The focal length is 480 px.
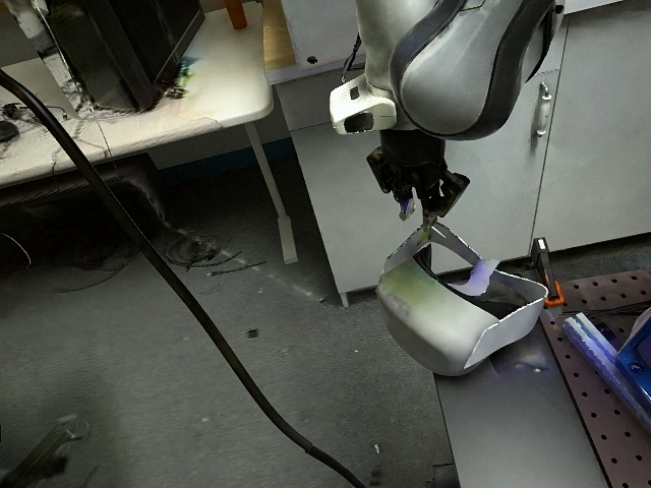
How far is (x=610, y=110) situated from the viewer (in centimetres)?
112.1

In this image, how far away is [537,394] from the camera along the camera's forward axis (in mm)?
588

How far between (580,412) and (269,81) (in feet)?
2.569

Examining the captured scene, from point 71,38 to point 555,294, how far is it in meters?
1.227

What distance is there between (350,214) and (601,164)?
66.6 cm

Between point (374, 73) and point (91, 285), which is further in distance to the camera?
point (91, 285)

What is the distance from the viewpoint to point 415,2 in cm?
40.2

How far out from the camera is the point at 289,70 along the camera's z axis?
952 mm

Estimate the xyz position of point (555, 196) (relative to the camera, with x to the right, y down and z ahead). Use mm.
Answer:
(634, -130, 1308)

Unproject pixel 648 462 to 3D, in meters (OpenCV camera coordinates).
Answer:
(0.344, 0.232, 0.507)

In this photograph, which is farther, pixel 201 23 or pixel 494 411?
pixel 201 23

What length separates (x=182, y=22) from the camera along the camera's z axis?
152.3cm

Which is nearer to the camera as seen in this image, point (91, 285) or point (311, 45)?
point (311, 45)

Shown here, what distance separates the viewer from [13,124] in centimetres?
139.2

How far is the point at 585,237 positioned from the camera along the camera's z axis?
1.444m

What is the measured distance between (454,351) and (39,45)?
4.128ft

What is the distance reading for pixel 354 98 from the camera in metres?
0.500
